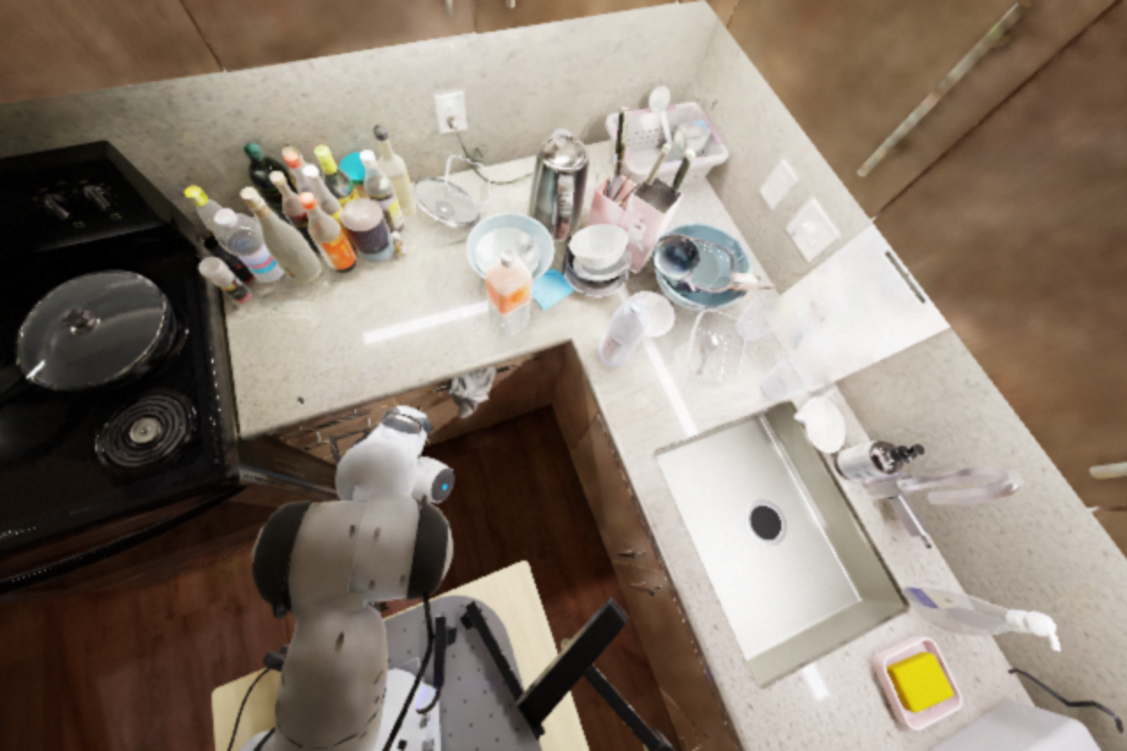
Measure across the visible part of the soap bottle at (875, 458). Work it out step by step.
Physical size ≈ 20.5 cm
Opposite edges: (834, 466), (923, 450)
Apparent size = sqrt((923 - 834)^2 + (466 - 450)^2) = 90 px
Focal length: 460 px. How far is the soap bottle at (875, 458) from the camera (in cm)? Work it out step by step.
Distance = focal length * physical size / apparent size = 460 * 20.5 / 90 = 104.8 cm
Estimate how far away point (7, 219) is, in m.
0.88
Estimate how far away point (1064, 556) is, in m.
0.82
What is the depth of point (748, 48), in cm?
74.7
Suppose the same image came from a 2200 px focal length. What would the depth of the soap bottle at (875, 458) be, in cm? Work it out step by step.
Distance = focal length * physical size / apparent size = 2200 * 20.5 / 90 = 501.1 cm
